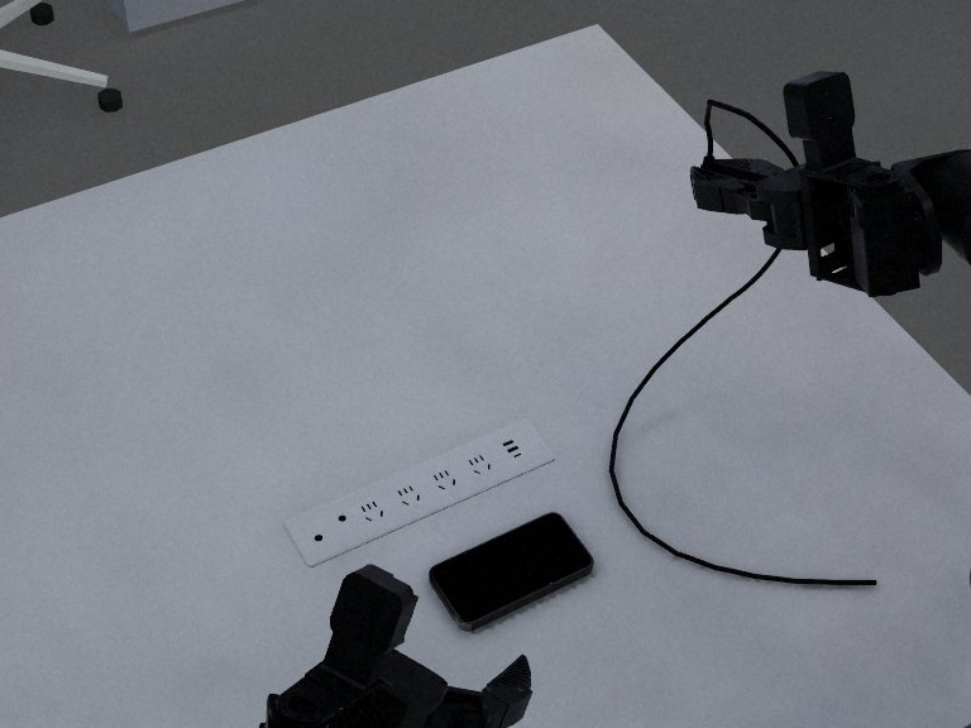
Lengthwise, the black smartphone at 532,570 comes in at around 0.15 metres.
In the real world, the longest dimension of the white usb socket panel at 451,482 is about 0.29 metres.
The estimated depth of the white usb socket panel at 451,482 from the camera is 1.56 metres.
